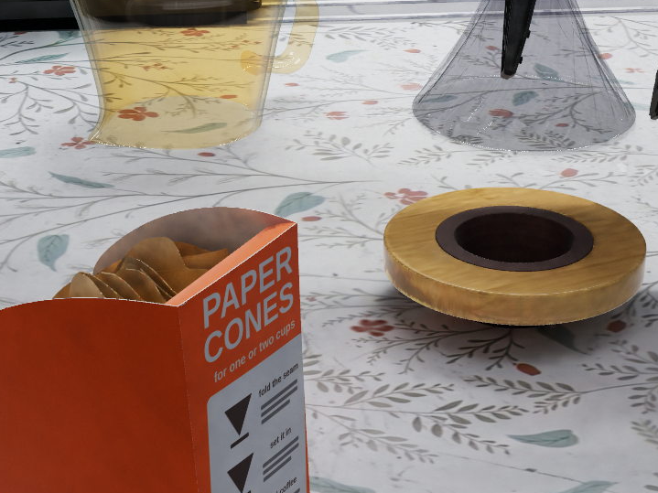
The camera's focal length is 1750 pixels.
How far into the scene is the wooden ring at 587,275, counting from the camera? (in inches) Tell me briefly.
Estimated at 25.1 inches.
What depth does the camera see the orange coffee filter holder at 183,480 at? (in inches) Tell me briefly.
The depth is 17.7 inches.
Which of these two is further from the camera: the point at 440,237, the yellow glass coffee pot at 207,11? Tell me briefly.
The yellow glass coffee pot at 207,11 is farther.
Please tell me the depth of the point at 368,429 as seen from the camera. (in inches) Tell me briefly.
23.3 inches, roughly.
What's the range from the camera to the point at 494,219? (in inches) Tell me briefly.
27.1 inches.
